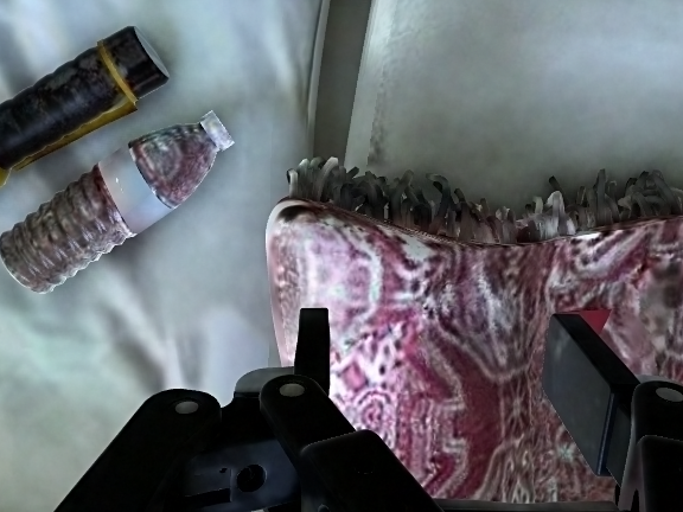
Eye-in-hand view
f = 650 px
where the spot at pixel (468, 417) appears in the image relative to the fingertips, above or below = below
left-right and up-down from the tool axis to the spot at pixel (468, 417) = 55 mm right; 133 mm down
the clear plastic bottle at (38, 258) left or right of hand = left
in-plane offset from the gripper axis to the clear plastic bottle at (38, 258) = 242 mm left; 79 mm down
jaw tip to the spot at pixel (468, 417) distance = 227 mm
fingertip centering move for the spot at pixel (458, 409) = 48 mm right; 127 mm down
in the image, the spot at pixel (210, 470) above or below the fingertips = below
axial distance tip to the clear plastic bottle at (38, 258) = 303 mm
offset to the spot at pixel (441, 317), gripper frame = 38 mm right; 77 mm down; 192 mm forward
